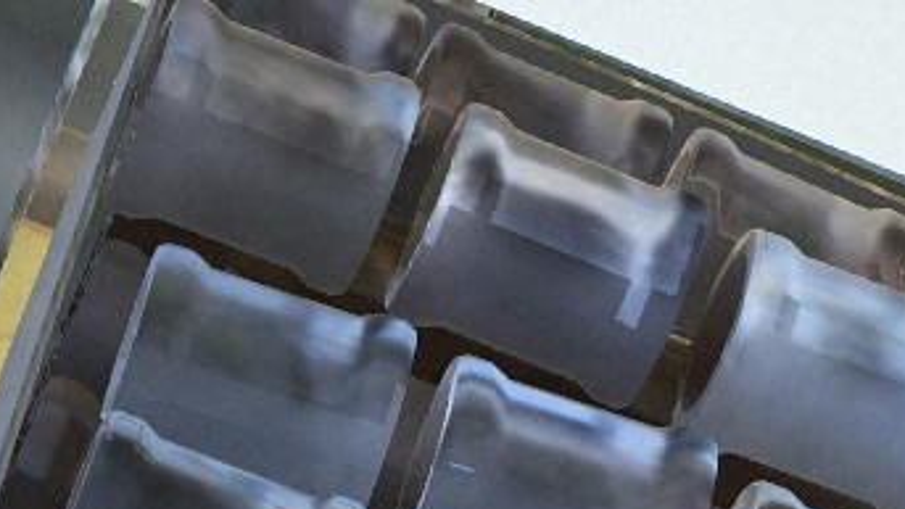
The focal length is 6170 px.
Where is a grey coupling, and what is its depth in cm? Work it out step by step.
Pixel: (325, 141)
Edge pixels: (224, 244), (300, 47)
Size in pixels = sqrt((300 - 224)^2 + (244 - 47)^2) = 211 px
True size ≈ 3.1 cm
Distance = focal length * true size / size in pixels = 6170 * 3.1 / 211 = 90.6 cm
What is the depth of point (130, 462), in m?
0.820
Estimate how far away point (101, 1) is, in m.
0.857
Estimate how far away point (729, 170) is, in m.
0.953
